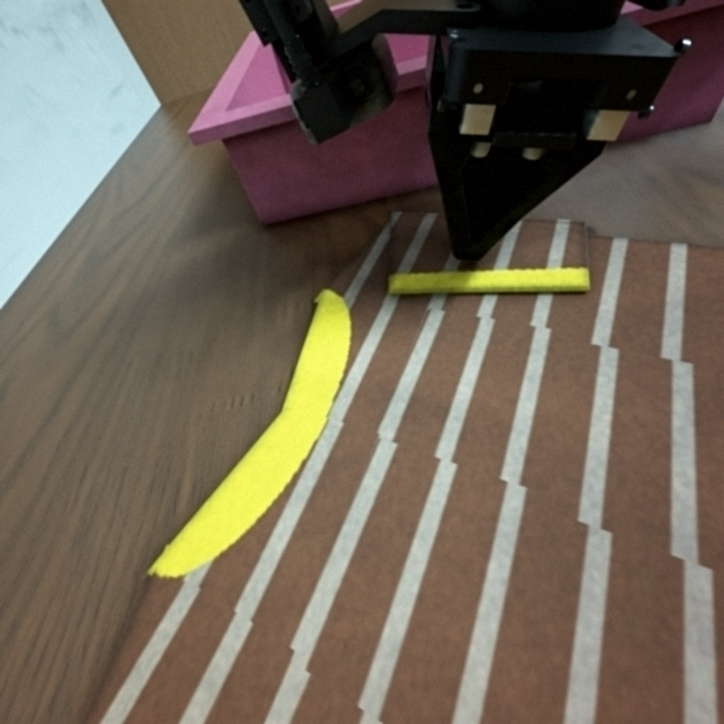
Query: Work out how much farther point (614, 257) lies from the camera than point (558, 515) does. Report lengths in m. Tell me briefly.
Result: Around 0.065 m deeper.
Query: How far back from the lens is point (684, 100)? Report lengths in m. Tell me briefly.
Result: 0.241 m from the camera.
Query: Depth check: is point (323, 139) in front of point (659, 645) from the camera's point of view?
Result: No.
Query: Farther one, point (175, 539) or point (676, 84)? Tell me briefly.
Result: Point (676, 84).
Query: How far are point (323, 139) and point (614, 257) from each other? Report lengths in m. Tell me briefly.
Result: It's about 0.161 m.
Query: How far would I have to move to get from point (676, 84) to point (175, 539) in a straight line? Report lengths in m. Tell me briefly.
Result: 0.390 m
